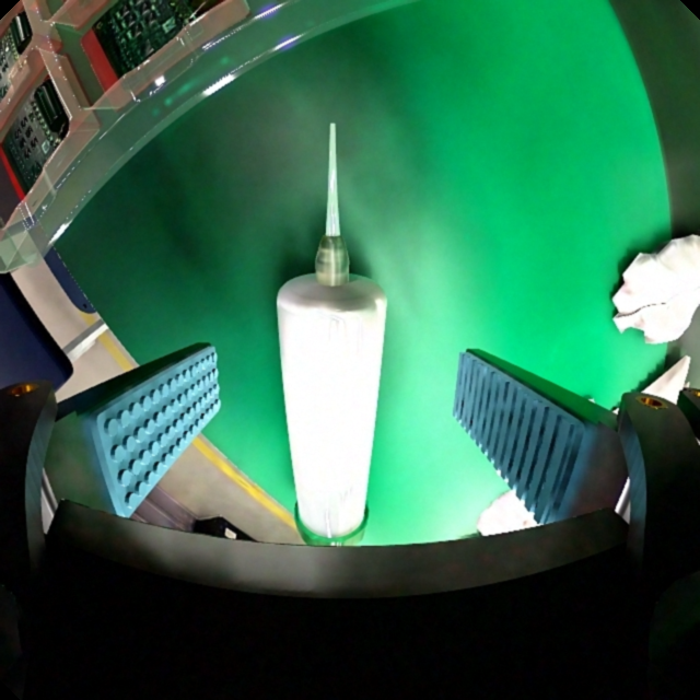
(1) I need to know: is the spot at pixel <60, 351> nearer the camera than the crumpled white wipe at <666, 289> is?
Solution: no
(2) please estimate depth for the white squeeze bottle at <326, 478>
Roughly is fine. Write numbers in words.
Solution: fifteen centimetres
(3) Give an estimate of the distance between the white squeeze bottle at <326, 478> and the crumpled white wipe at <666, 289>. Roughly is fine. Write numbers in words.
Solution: twenty-one centimetres
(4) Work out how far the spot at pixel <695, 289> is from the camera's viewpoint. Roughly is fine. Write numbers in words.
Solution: twelve centimetres
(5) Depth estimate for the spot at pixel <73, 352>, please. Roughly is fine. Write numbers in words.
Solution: sixty centimetres
